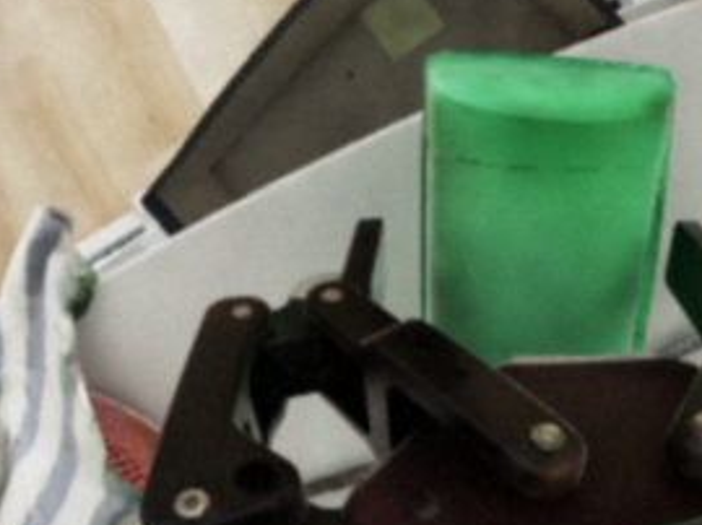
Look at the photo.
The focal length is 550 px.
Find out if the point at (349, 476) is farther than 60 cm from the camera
No
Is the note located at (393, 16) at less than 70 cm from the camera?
Yes
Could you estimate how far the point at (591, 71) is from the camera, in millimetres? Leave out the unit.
146
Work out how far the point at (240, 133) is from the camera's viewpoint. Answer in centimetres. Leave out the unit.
45.0
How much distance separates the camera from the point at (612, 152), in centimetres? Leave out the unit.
12.9
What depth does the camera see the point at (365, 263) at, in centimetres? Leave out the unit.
13.0
